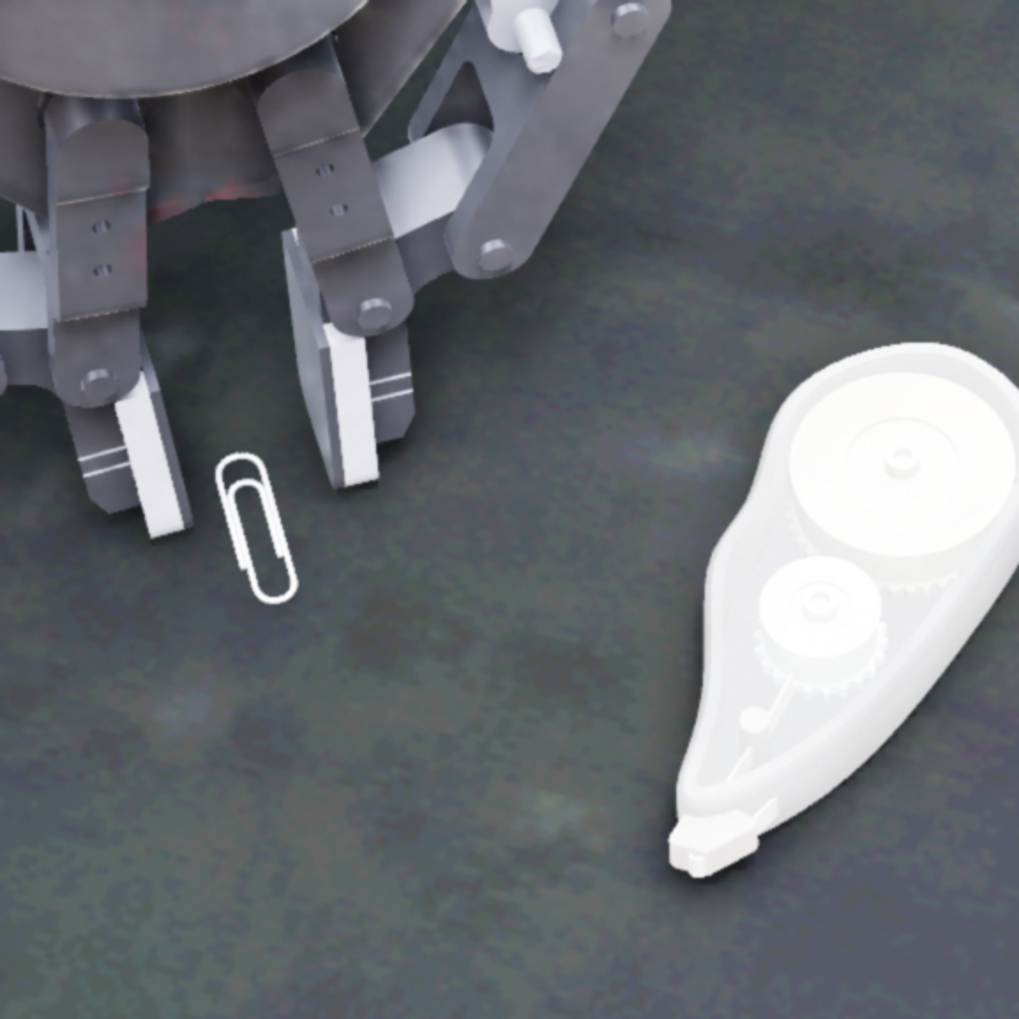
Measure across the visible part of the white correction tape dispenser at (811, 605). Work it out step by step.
True size ≈ 3.7 cm
Opposite edges: (711, 555), (943, 671)
Size in pixels = √((943 − 711)² + (671 − 555)²) = 259 px
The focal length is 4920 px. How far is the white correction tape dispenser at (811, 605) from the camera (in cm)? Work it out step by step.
Distance from the camera = focal length × true size / size in pixels = 4920 × 3.7 / 259 = 70.3 cm
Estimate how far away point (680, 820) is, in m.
0.68
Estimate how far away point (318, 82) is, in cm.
63.3
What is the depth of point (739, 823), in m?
0.68
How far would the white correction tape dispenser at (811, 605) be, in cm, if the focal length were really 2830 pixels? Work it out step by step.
Distance from the camera = focal length × true size / size in pixels = 2830 × 3.7 / 259 = 40.4 cm
